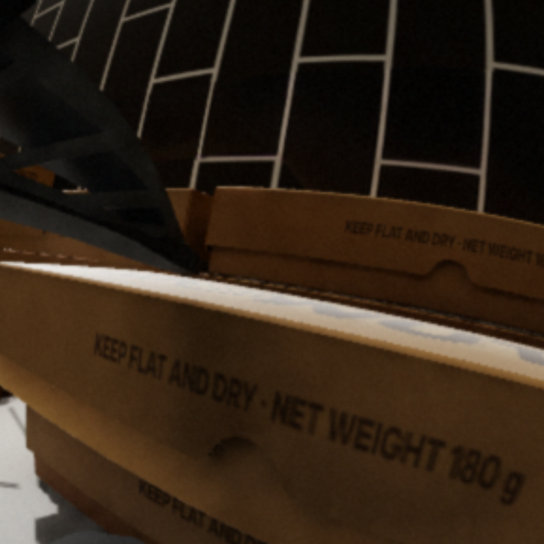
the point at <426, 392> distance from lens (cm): 6.8
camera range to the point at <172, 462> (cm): 9.9
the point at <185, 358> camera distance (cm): 9.6
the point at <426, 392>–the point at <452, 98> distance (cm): 29.6
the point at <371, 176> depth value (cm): 31.4
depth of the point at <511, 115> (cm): 27.3
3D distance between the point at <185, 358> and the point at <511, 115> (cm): 30.1
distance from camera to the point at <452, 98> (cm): 29.2
